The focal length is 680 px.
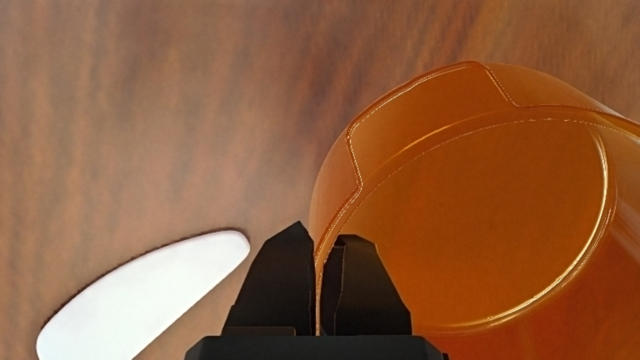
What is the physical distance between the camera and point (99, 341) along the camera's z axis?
0.668ft

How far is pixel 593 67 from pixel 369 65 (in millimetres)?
60

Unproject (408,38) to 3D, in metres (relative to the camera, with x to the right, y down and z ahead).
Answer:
(0.022, -0.036, 0.173)

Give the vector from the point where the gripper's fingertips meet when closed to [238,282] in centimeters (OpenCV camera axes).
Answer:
(-2.4, 1.0, 5.7)

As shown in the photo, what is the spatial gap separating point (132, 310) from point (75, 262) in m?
0.021

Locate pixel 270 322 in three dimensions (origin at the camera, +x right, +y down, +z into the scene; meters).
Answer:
(-0.008, 0.024, 0.114)

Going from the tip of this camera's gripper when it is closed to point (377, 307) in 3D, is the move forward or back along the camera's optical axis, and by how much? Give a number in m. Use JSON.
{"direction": "back", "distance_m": 0.032}

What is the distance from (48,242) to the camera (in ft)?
0.631

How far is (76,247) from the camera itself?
19.4cm

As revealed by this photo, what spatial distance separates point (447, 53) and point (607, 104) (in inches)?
1.91

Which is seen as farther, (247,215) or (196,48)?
(247,215)

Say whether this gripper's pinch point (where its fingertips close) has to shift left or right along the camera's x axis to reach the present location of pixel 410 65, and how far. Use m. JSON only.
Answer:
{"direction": "right", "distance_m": 0.024}

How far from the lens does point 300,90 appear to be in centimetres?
17.7

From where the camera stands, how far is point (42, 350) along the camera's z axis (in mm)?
204

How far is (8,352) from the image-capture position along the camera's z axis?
21.0 cm

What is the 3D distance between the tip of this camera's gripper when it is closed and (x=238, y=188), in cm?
5.1

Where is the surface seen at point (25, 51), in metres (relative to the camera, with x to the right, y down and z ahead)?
(-0.072, -0.031, 0.167)

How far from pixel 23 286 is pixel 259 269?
0.343 ft

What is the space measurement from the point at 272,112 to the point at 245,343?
4.38 inches

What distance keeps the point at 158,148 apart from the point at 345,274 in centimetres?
7.8

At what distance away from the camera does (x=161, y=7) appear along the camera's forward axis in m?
0.165

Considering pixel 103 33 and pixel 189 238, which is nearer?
pixel 103 33

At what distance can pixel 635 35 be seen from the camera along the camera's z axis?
0.178 meters

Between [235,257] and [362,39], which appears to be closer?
[362,39]

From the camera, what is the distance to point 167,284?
19.8cm
